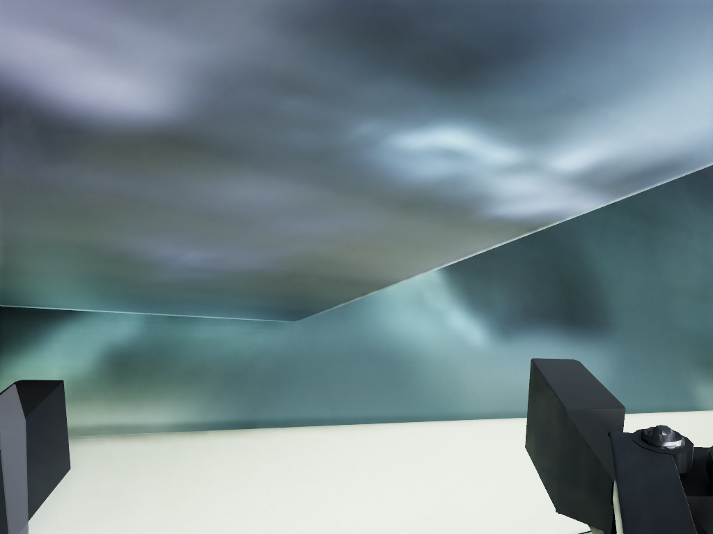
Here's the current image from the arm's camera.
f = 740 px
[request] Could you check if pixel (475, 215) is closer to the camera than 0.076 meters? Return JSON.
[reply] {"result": false}
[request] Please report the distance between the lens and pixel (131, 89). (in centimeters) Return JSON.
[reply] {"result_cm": 7.8}
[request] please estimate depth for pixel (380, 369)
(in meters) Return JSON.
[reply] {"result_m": 0.234}
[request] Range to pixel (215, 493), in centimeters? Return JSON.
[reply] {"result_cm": 17.4}
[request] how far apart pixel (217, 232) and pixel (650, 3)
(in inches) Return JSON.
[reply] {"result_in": 2.9}
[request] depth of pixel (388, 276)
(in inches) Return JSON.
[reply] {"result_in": 6.5}
